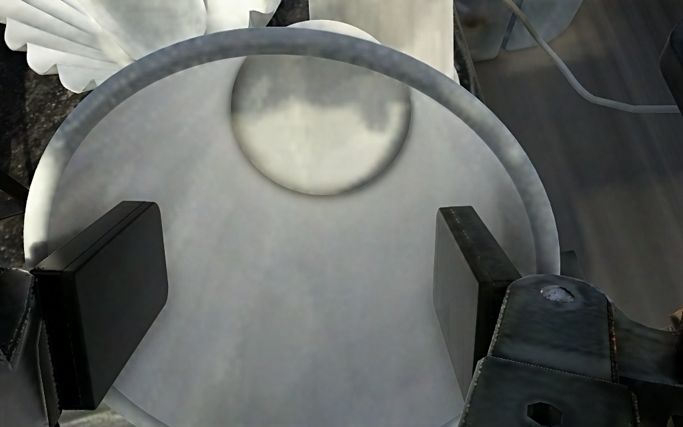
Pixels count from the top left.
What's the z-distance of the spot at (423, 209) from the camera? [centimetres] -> About 15.5 centimetres.
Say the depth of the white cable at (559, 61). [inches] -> About 27.3 inches.
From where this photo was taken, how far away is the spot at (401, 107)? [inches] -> About 7.2 inches.
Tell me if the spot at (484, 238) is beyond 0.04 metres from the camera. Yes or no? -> Yes.
